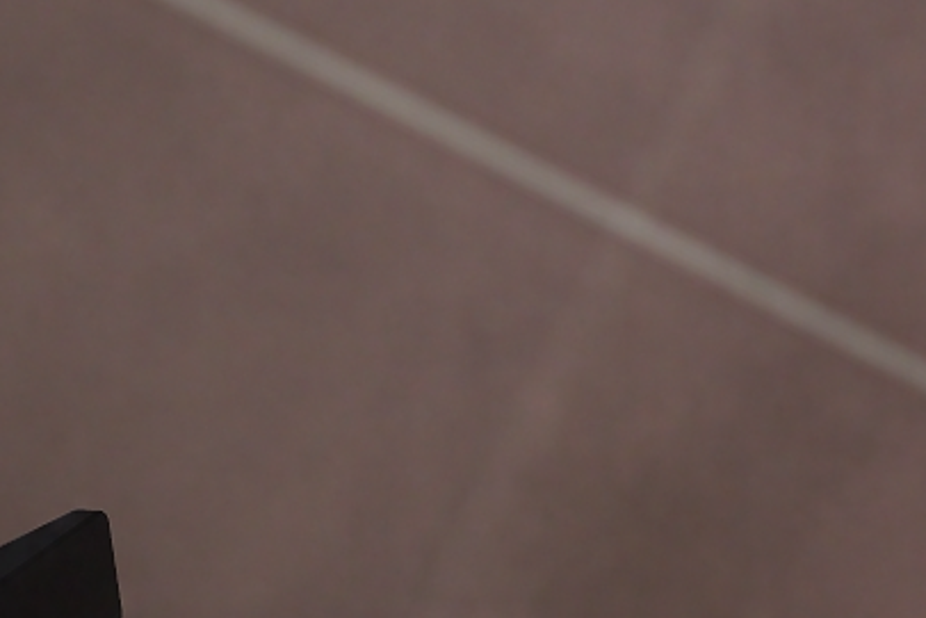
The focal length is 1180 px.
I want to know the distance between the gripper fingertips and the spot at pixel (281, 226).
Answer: The fingertips are 164 mm from the spot at pixel (281, 226).
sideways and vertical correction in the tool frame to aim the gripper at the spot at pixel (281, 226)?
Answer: To center the spot at pixel (281, 226) on the tool axis, the gripper moves 74 mm left and 32 mm down.
